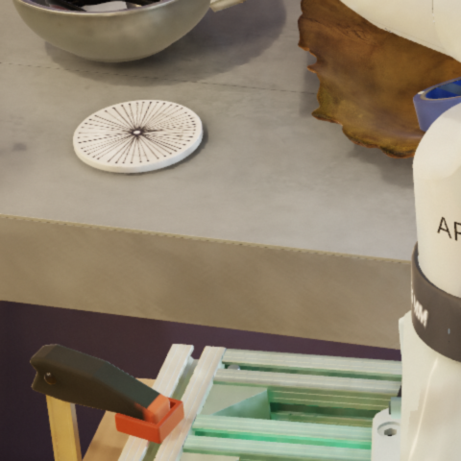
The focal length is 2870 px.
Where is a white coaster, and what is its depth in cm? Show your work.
Location: (139, 141)
Endpoints: (72, 136), (202, 136)
Size in pixels = 202 - 72 = 130 px
True size ≈ 10.5 cm
Distance from the camera = focal length * true size / size in pixels = 2870 * 10.5 / 130 = 231.8 cm
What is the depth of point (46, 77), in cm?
239.6
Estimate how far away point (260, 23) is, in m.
2.45
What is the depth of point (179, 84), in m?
2.37
